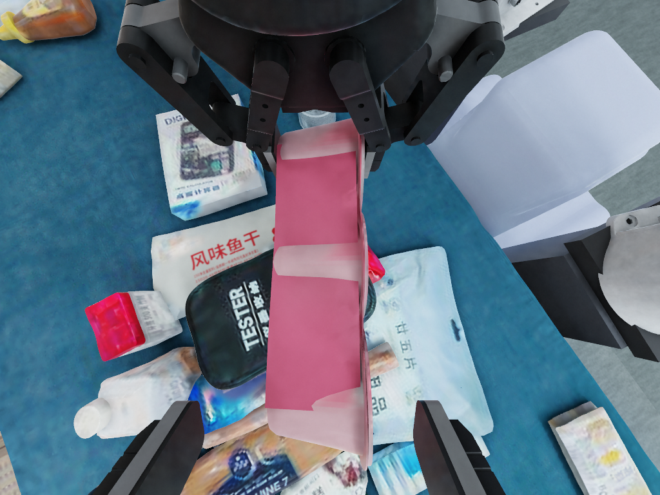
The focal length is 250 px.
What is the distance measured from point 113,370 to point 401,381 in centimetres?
37.7

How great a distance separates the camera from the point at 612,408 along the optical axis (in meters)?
0.320

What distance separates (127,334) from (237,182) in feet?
0.706

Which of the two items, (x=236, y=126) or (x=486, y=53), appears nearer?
(x=486, y=53)

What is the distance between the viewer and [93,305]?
10.65 inches

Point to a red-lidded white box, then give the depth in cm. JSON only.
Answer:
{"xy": [116, 330], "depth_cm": 26.6}

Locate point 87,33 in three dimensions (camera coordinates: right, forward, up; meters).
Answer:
(-0.398, 0.406, 0.352)

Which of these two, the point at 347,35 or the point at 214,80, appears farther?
the point at 214,80

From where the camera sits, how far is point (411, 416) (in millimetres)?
304

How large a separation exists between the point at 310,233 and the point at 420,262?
23.7cm

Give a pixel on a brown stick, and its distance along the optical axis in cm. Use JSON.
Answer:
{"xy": [258, 421], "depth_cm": 28.7}

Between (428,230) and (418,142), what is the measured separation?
0.807ft

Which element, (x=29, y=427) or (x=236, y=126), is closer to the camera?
(x=236, y=126)

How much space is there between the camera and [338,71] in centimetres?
8.5

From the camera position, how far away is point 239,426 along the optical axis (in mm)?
286

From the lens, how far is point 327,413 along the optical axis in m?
0.123

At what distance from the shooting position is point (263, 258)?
0.291 metres

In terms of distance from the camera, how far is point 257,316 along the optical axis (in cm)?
27.7

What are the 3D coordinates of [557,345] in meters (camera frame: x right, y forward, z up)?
(0.305, 0.333, -0.131)
